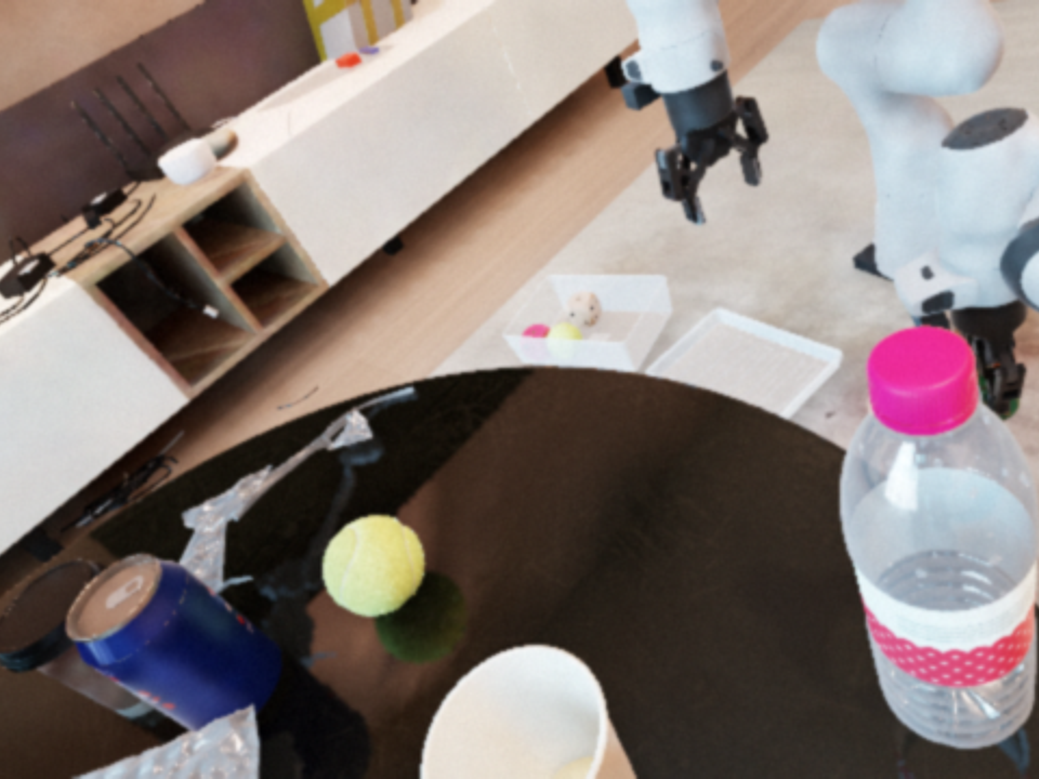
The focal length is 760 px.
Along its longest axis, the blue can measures 123 millimetres.
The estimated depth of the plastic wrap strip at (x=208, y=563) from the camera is 509 millimetres.
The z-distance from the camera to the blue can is 448 millimetres.
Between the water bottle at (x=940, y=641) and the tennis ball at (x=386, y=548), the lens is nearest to the water bottle.
